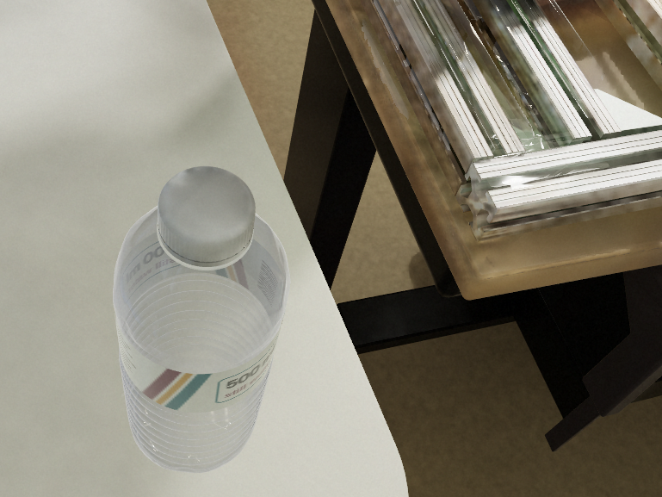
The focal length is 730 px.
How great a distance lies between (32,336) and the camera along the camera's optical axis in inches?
15.30

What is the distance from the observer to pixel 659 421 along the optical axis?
1288mm

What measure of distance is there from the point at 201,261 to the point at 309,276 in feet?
0.727

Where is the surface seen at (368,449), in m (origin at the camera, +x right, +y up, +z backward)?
(0.020, -0.107, -0.390)

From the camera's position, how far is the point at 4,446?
0.356m

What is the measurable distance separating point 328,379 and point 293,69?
126.5 cm

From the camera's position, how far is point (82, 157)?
1.498 feet

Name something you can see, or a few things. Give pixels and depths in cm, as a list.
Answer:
- water bottle (211, 344): 23.8 cm

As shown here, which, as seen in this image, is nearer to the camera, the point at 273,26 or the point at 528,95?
the point at 528,95

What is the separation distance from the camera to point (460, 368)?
4.170ft

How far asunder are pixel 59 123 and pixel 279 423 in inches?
9.48

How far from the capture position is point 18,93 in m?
0.474

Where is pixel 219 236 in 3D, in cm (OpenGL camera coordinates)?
(-3.3, 0.4, -21.5)

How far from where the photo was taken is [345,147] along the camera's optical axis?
2.296ft

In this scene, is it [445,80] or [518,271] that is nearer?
[518,271]

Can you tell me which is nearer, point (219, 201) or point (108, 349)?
point (219, 201)

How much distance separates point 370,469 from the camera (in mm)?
384

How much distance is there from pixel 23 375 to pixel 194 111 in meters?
0.209
